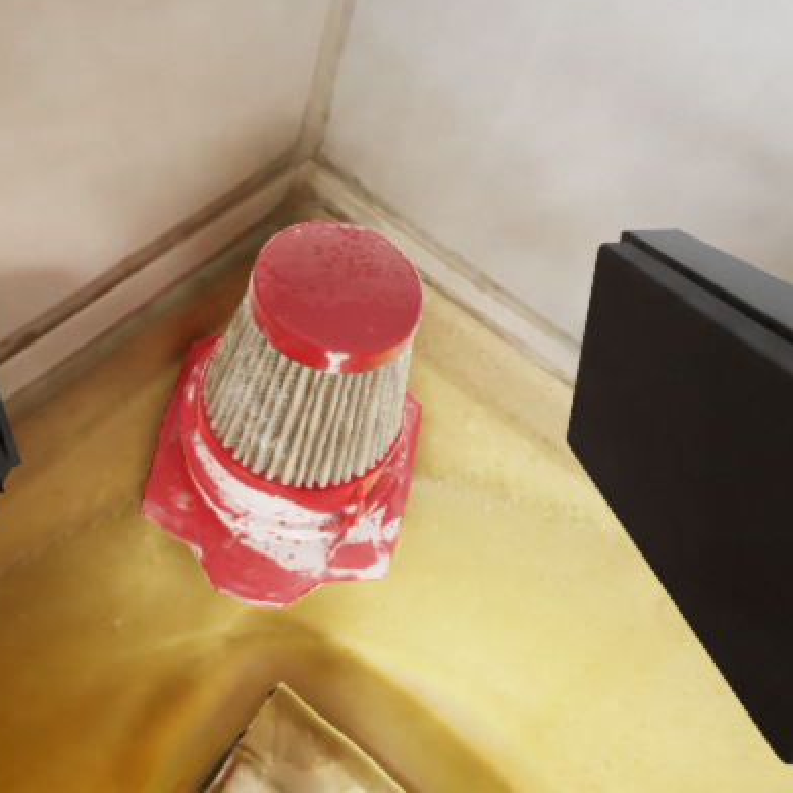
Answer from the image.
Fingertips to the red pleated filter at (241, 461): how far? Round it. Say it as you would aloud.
Five inches
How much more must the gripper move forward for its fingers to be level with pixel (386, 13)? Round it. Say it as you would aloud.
Eight inches
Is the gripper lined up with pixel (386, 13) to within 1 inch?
No
